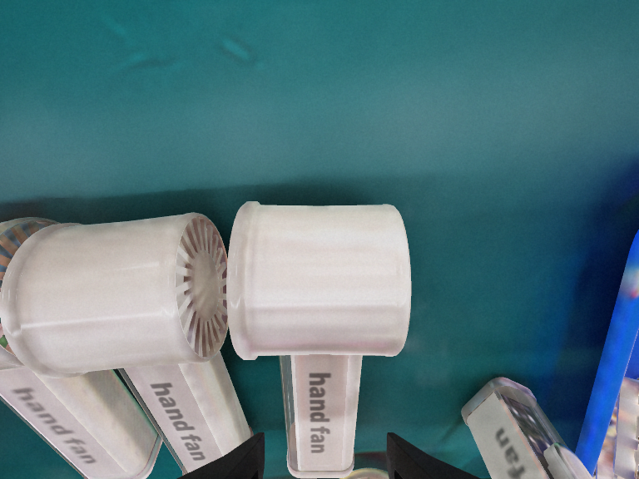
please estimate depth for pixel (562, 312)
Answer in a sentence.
The estimated depth of pixel (562, 312) from the camera is 7.0 inches.
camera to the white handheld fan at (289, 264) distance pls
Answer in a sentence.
The z-distance from the camera to the white handheld fan at (289, 264) is 4.2 inches.
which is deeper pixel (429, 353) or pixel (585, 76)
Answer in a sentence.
In terms of distance to the camera, between pixel (429, 353) and pixel (585, 76) the larger belongs to pixel (429, 353).
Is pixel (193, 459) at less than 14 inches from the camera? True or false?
True.
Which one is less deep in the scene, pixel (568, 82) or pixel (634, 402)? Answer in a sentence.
When pixel (568, 82) and pixel (634, 402) are compared by distance to the camera, the closer is pixel (568, 82).
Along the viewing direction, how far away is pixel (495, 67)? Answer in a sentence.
The camera is separated from pixel (495, 67) by 5.1 inches.
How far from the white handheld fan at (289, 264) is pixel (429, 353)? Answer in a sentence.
As the crow flies, pixel (429, 353) to the white handheld fan at (289, 264) is 4.8 inches.
